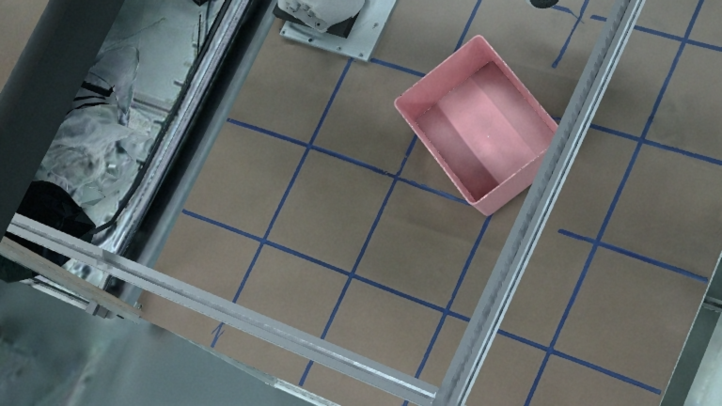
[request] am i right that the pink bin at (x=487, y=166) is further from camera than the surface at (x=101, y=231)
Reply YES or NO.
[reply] NO
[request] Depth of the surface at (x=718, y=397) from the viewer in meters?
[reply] 2.64m
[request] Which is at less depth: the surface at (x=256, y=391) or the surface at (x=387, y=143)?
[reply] the surface at (x=387, y=143)
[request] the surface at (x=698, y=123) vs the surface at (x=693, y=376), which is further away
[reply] the surface at (x=693, y=376)
